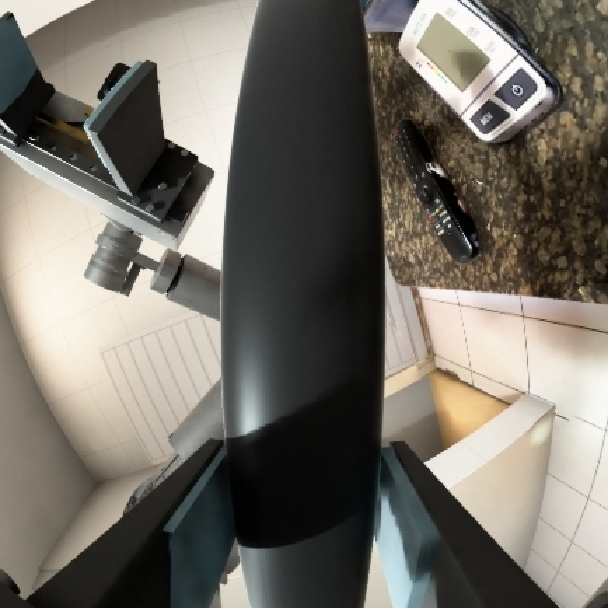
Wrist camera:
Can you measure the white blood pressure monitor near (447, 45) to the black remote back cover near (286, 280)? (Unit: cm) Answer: 26.4 cm.
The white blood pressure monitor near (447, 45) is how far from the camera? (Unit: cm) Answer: 17.0 cm.
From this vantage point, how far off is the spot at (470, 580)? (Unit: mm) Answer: 23 mm.
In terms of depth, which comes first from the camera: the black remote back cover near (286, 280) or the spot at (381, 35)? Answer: The black remote back cover near (286, 280).
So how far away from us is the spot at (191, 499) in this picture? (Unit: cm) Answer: 4.7 cm.
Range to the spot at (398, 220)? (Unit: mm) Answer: 449 mm.
